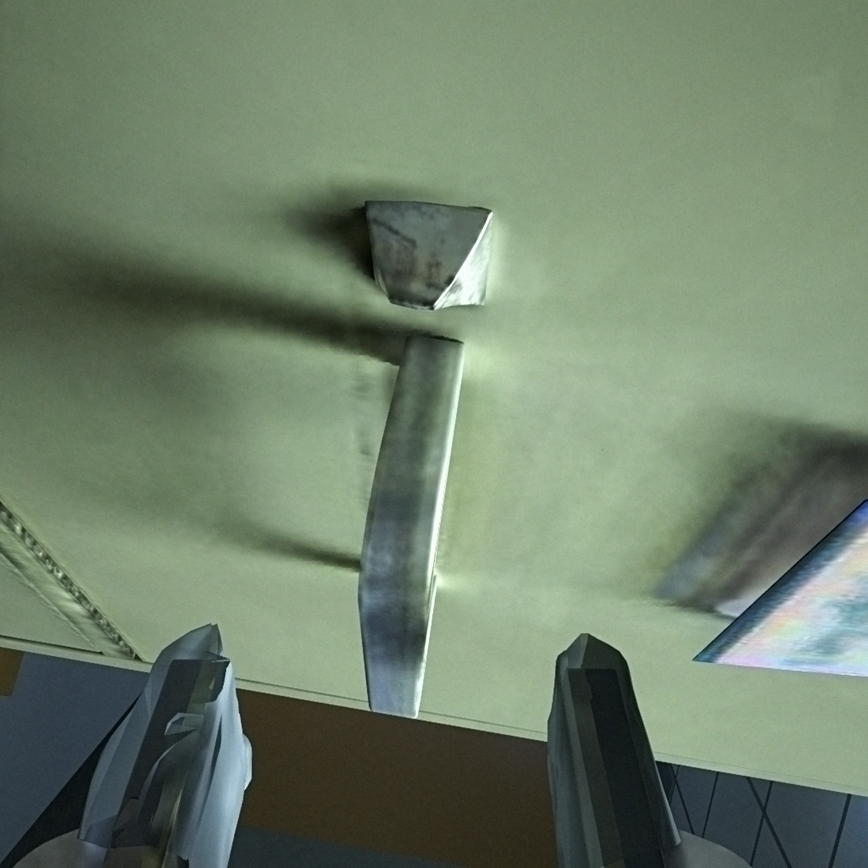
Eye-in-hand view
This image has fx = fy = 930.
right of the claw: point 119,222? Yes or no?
No.

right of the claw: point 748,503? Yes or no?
Yes.

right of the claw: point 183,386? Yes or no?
No.

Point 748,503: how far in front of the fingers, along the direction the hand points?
Around 1.8 cm.

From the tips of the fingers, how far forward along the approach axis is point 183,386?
Around 2.5 cm.

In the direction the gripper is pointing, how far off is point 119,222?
Around 0.6 cm.

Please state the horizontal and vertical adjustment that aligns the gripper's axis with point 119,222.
Left by 3.2 cm, then up by 6.8 cm.

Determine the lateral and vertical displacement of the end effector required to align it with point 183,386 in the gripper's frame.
Left by 3.3 cm, then up by 3.6 cm.

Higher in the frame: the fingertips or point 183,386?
Point 183,386.

